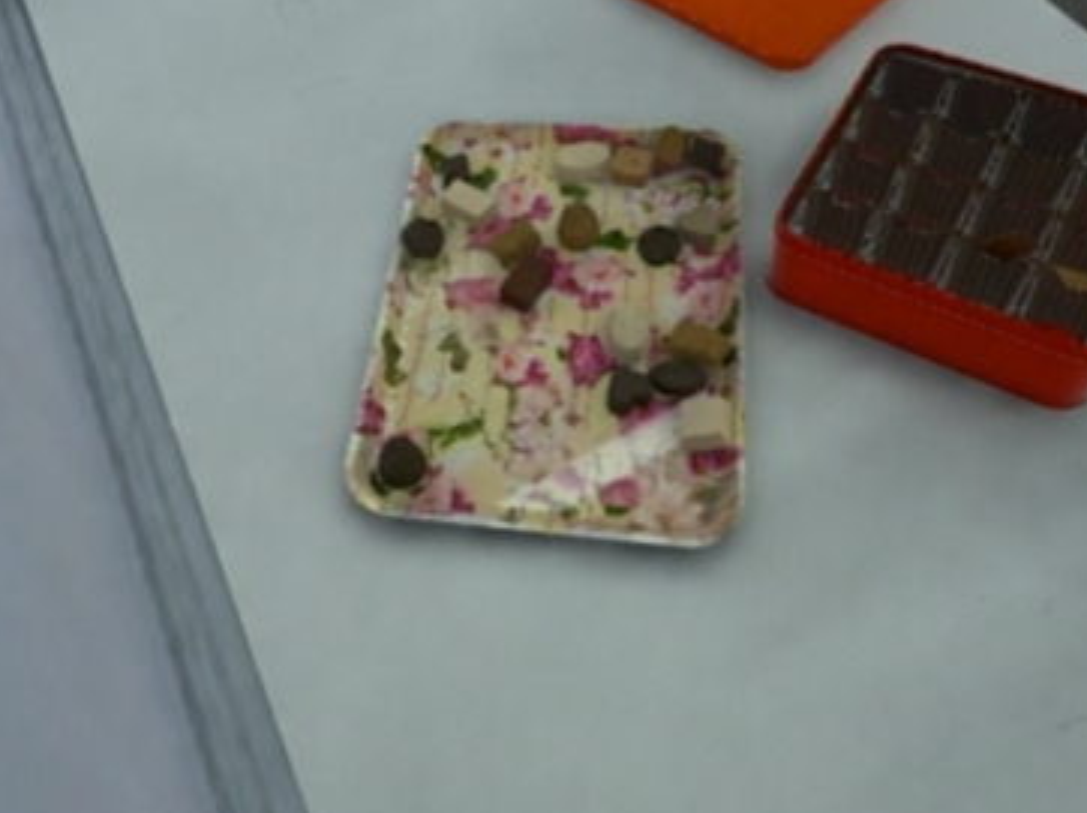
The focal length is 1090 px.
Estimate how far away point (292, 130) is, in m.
0.810
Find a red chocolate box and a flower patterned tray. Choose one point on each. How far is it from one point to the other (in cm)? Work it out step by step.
Red chocolate box: at (941, 343), depth ~ 60.6 cm
Flower patterned tray: at (517, 442), depth ~ 62.1 cm
Gap across the image ~ 24.1 cm
Depth gap = 62.1 - 60.6 = 1.5 cm
Total distance = sqrt(gap across the image**2 + depth gap**2) = sqrt(24.1**2 + 1.5**2) = 24.1 cm
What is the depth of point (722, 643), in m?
0.542
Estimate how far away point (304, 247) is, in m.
0.738
